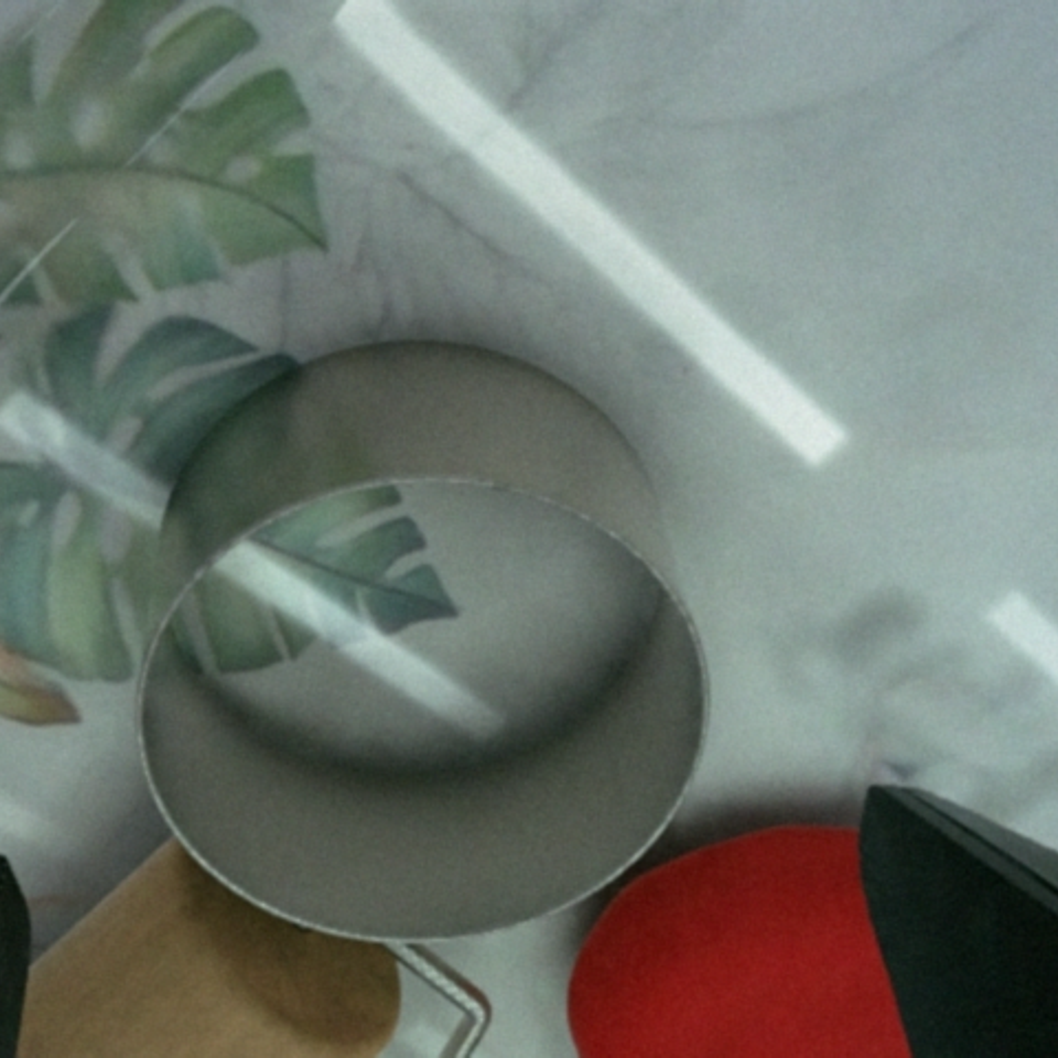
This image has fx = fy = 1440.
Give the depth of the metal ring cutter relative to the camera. approximately 166 mm
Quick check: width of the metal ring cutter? approximately 72 mm
